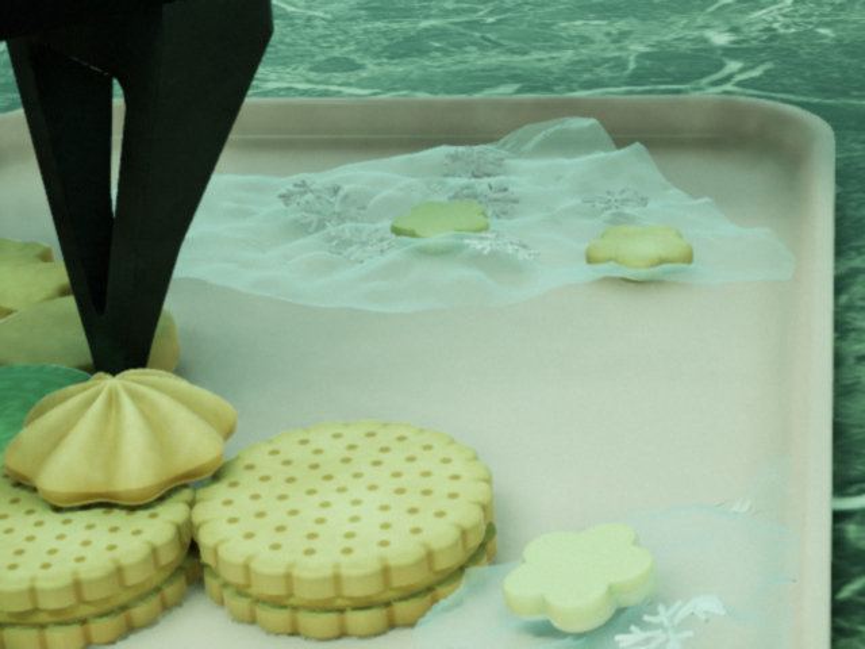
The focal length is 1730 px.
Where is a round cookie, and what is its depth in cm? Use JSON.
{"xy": [275, 511], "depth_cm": 25.6}
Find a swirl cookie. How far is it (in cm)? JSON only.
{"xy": [70, 430], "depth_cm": 26.1}
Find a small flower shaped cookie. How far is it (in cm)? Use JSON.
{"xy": [664, 239], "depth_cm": 35.5}
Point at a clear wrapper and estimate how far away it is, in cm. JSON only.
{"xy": [519, 191], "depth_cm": 39.1}
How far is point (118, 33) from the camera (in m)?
0.26
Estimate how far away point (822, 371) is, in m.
0.29
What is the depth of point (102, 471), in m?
0.26
